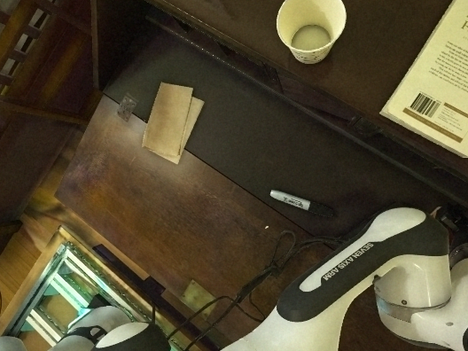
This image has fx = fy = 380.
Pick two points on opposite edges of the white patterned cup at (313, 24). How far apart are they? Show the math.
Actual size ≈ 8.6 cm
Edge pixels: (282, 4), (336, 39)
Size in pixels = √((336 - 282)² + (39 - 4)²) = 64 px
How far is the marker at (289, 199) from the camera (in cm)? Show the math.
Actual size ≈ 8.7 cm
Edge pixels: (270, 192), (309, 206)
Size in pixels = √((309 - 270)² + (206 - 192)²) = 41 px
Distance = focal length × actual size / size in pixels = 380 × 8.7 / 41 = 80.6 cm
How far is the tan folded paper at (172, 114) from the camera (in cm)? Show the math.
Actual size ≈ 18.1 cm
Edge pixels: (156, 154), (185, 86)
Size in pixels = √((185 - 156)² + (154 - 86)²) = 74 px
Distance = focal length × actual size / size in pixels = 380 × 18.1 / 74 = 92.9 cm
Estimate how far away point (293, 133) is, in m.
0.855
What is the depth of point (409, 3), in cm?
57.3
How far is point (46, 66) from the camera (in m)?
1.545
